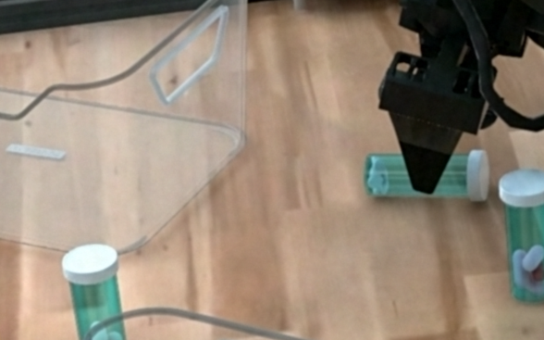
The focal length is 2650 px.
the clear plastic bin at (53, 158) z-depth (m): 1.34
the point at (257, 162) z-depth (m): 1.44
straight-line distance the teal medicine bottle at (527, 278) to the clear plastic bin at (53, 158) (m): 0.25
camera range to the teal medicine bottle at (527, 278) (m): 1.28
